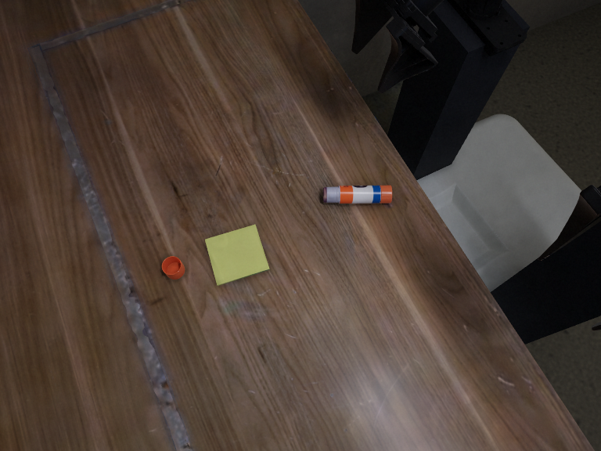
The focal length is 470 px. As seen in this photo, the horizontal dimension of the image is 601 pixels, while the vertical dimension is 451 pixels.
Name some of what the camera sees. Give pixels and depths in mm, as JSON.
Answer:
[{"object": "small orange toy cup", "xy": [175, 269], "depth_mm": 686}]

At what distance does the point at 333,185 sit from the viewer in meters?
0.74

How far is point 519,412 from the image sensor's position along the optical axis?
2.004 ft

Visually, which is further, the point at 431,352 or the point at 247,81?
the point at 247,81

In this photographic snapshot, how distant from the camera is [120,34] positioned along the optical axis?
870mm

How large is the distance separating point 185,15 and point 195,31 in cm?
4.7

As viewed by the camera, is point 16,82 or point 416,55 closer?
point 416,55

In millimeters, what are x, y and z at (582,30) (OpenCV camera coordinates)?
(1212, -835, 2013)

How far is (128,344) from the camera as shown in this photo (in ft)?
2.12

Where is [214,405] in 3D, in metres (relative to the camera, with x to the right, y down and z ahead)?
(-0.112, 0.235, 0.614)

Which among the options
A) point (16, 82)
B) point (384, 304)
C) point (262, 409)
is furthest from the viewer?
point (16, 82)

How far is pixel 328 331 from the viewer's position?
2.139 feet

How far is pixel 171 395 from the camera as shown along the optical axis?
0.62 metres

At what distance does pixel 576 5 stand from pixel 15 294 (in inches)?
91.70

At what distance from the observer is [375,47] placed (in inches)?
64.85

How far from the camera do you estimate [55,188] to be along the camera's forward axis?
29.19 inches

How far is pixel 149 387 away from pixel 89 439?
0.09 metres

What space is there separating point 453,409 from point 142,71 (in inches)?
29.07
